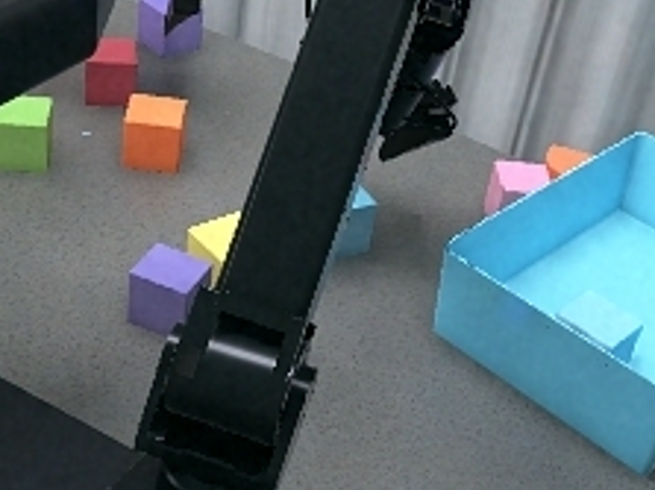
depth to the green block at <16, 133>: 114 cm.
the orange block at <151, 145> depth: 118 cm.
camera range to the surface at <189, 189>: 119 cm.
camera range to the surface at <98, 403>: 93 cm.
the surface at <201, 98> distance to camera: 134 cm.
